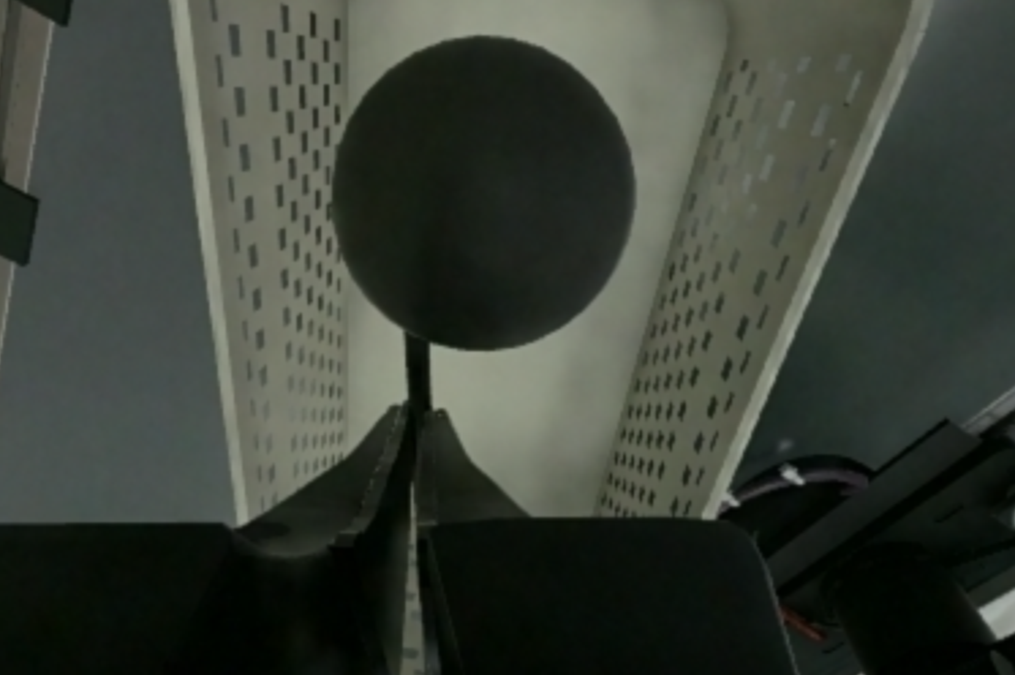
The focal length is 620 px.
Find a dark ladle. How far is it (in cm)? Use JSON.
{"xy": [477, 229], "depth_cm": 10.4}
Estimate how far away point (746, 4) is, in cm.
20.7
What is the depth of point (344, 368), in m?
0.317
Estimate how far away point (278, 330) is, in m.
0.233
